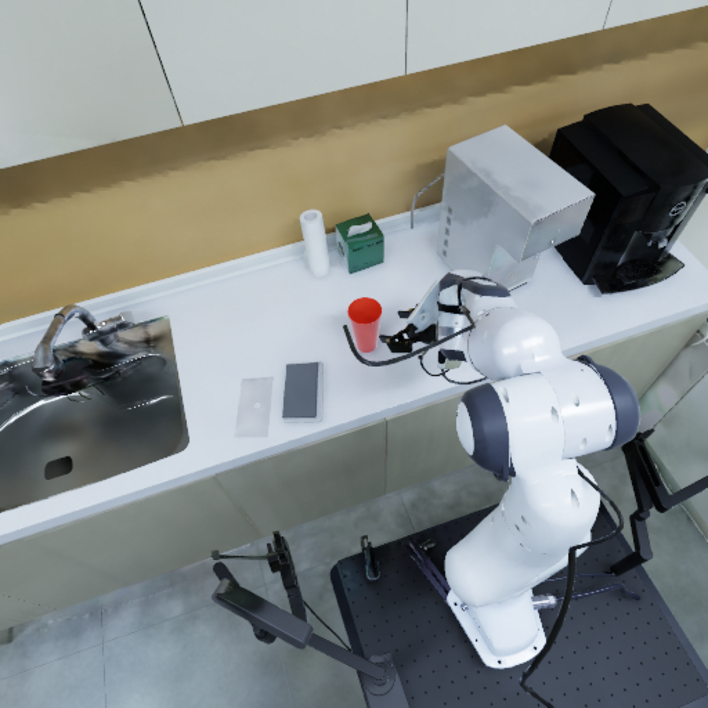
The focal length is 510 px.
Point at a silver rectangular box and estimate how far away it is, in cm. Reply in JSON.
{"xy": [516, 213], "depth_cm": 114.6}
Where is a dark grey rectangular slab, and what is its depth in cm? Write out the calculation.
Location: (304, 405)
Edge pixels: (283, 392), (323, 392)
Size in the image = 323 - 283 = 40 px
Actual size ≈ 10.1 cm
Distance = focal length * actual size / size in the image = 510 * 10.1 / 40 = 128.8 cm
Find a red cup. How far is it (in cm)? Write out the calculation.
Location: (365, 338)
Edge pixels: (364, 297), (364, 352)
Size in the image = 352 - 297 = 55 px
Actual size ≈ 15.3 cm
Distance = focal length * actual size / size in the image = 510 * 15.3 / 55 = 141.9 cm
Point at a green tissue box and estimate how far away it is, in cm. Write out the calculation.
Location: (353, 246)
Edge pixels: (351, 218), (369, 266)
Size in the image = sqrt((369 - 351)^2 + (266 - 218)^2) = 51 px
Actual size ≈ 15.1 cm
Distance = focal length * actual size / size in the image = 510 * 15.1 / 51 = 151.0 cm
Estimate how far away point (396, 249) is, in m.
1.618
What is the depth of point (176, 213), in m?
1.384
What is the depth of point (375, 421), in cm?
139.3
